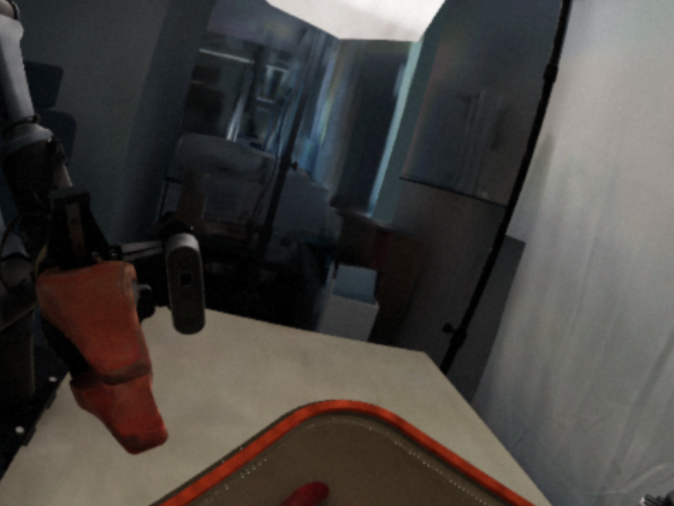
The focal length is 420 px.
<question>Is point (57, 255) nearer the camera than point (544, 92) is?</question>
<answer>Yes.</answer>
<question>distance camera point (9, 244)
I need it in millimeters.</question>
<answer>323</answer>
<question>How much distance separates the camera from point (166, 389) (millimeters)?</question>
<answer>524</answer>
